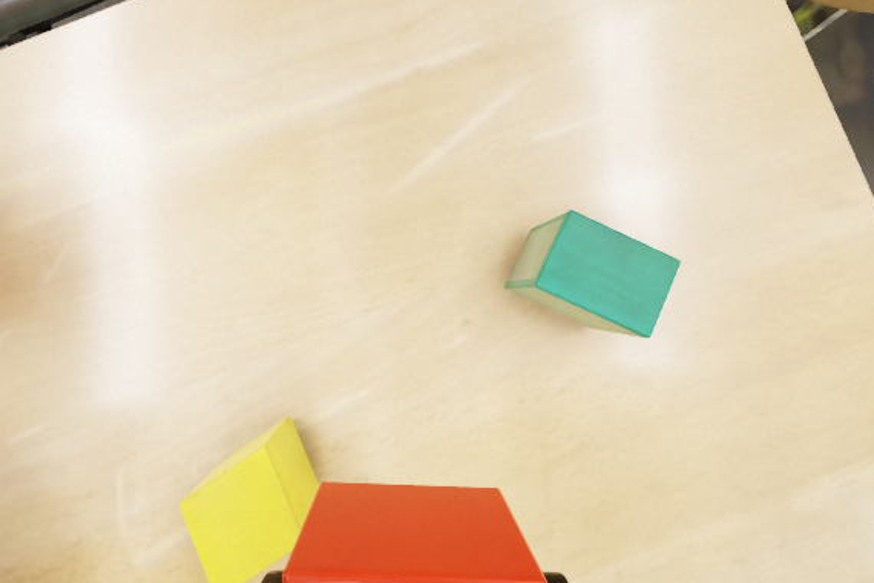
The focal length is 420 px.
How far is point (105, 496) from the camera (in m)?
0.166
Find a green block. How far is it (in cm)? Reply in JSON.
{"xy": [558, 258], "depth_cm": 13.0}
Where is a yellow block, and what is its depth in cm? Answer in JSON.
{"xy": [273, 511], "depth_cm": 13.2}
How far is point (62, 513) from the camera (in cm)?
16.6
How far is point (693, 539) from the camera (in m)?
0.165
